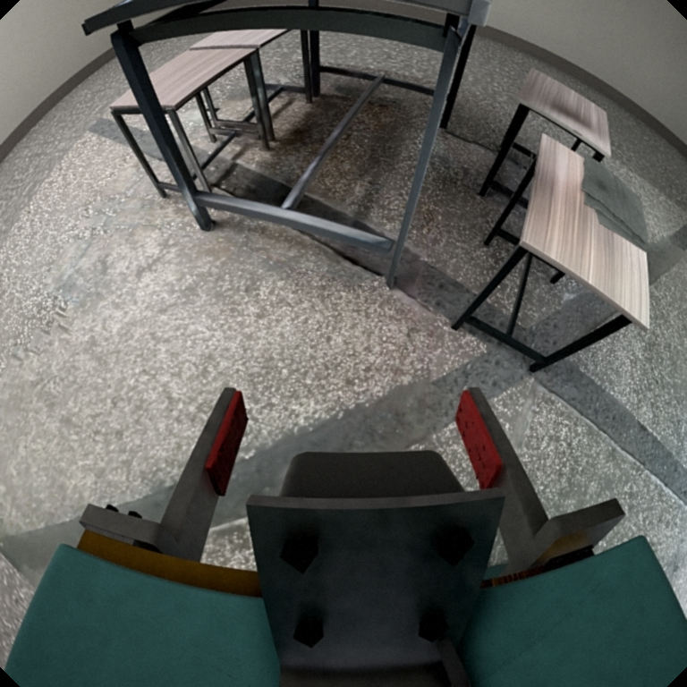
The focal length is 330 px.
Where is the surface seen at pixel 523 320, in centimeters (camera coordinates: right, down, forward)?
(54.6, -6.9, 88.0)

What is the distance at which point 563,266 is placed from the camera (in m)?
0.43

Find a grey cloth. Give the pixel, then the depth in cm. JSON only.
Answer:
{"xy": [616, 199], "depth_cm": 49.1}

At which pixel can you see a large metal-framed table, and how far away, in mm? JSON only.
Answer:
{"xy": [405, 32], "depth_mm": 288}

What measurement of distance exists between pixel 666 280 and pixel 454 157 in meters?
1.19

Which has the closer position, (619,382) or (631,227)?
(631,227)

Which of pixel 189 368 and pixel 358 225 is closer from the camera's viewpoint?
pixel 189 368

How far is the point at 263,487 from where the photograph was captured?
71.9 cm

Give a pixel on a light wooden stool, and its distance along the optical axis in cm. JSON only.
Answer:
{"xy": [553, 192], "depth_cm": 48.8}

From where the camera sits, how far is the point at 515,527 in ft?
0.24

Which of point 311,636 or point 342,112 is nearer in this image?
point 311,636

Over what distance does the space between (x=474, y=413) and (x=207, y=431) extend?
9.4 centimetres

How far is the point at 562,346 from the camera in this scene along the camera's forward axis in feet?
2.81

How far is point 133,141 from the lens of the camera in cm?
73.1

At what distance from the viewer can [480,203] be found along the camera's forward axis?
40.09 inches

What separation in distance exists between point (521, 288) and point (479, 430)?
863 millimetres

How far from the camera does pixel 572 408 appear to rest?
794 millimetres

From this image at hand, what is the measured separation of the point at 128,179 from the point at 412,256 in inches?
47.39

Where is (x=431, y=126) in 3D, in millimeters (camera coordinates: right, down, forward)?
(133, -327, 402)

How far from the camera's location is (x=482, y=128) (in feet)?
3.88
